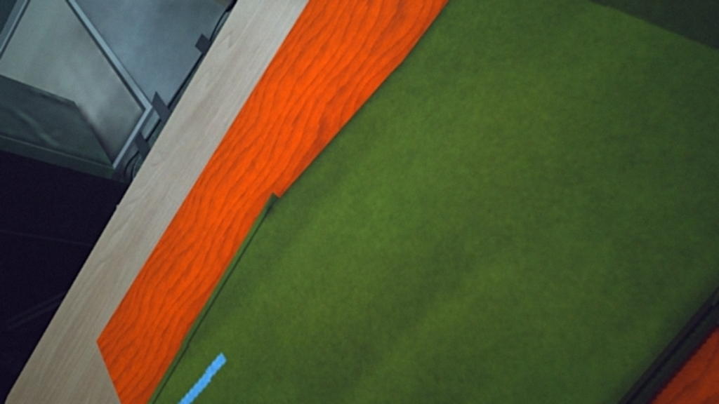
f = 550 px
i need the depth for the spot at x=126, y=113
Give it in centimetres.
Maybe 187.0 centimetres.
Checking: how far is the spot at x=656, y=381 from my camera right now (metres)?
Its depth is about 0.141 metres.
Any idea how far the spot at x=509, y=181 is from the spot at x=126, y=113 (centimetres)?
That's roughly 191.9 centimetres.
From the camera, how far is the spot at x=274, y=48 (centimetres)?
Looks like 42.6 centimetres.
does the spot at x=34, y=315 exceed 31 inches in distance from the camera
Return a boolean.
true
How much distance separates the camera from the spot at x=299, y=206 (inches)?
I'd estimate 8.9 inches.
